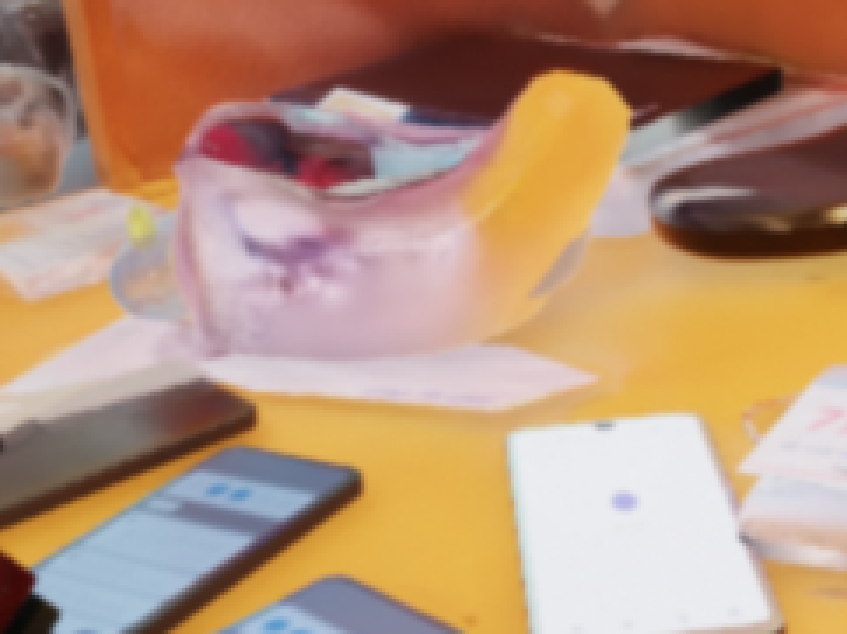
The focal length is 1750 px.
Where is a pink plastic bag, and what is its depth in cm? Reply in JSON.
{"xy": [386, 281], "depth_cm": 72.5}
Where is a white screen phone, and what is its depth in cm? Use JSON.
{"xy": [631, 492], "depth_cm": 61.7}
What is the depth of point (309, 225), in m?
0.727
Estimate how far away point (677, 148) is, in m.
0.923
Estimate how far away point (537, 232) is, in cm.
73.2
